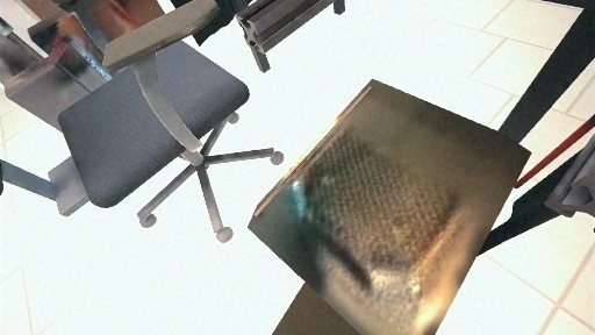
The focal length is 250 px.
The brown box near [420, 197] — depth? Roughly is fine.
About 35 centimetres
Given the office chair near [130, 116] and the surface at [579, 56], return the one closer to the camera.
The surface at [579, 56]
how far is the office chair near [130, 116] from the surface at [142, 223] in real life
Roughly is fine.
About 48 centimetres
